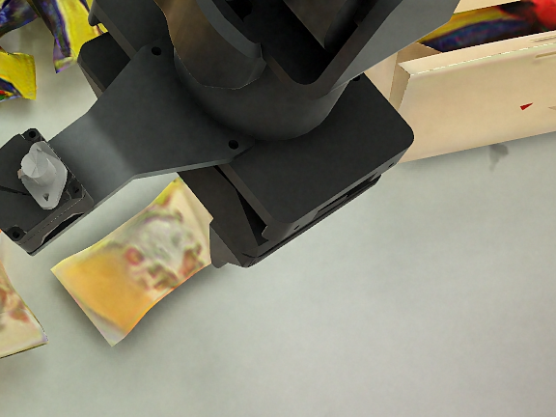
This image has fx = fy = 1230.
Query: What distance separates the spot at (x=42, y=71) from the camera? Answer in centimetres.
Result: 53.8
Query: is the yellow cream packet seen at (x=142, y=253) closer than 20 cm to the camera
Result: no
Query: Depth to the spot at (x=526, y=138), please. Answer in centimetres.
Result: 55.0
